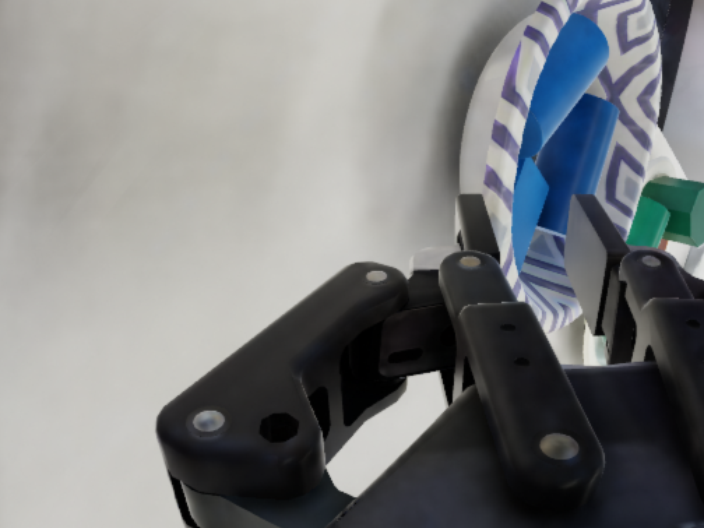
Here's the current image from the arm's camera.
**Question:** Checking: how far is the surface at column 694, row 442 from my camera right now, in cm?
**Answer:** about 7.6 cm

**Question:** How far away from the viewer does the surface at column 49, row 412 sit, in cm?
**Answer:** about 14.6 cm

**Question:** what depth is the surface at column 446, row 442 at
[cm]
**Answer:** about 8.7 cm

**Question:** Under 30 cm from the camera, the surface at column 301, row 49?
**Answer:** yes

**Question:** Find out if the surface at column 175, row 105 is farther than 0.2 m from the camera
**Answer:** no

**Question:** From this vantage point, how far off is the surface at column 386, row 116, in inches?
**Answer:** about 8.0 in

